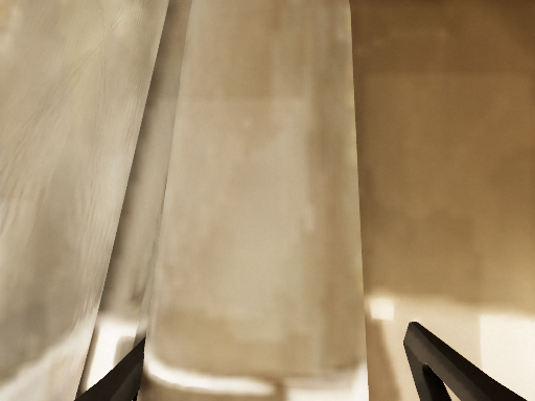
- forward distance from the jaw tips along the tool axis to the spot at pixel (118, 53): 38 millimetres
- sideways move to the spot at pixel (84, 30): 68 millimetres to the left
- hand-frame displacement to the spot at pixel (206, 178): 30 millimetres to the left, then 66 millimetres up, then 9 millimetres forward
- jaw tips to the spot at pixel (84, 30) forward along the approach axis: 24 millimetres
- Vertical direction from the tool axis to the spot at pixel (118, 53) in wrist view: Up
